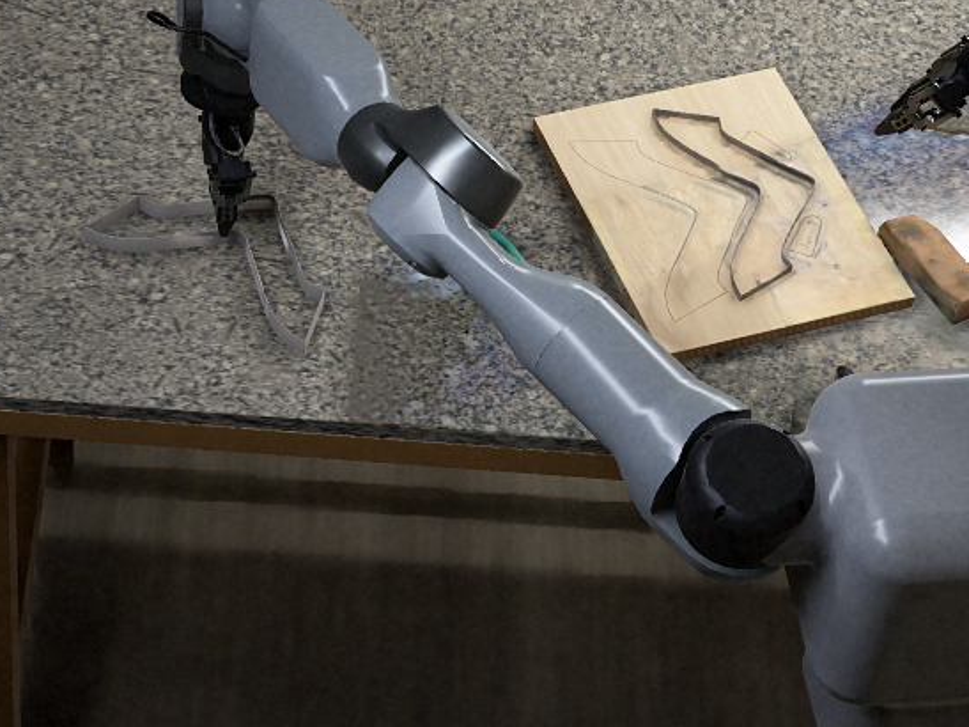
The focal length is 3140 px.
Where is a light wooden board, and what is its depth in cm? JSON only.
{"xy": [670, 289], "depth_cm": 301.7}
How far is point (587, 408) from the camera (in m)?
2.45
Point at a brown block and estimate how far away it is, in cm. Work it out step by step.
Location: (918, 254)
Edge pixels: (914, 280), (954, 246)
Size in the image = √((954 - 914)² + (280 - 246)²) = 52 px
True size ≈ 5.1 cm
Depth = focal length · true size / size in the image = 3140 · 5.1 / 52 = 308.0 cm
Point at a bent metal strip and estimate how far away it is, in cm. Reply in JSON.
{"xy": [193, 236], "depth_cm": 301.6}
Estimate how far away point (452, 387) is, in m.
2.94
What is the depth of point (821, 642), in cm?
246.0
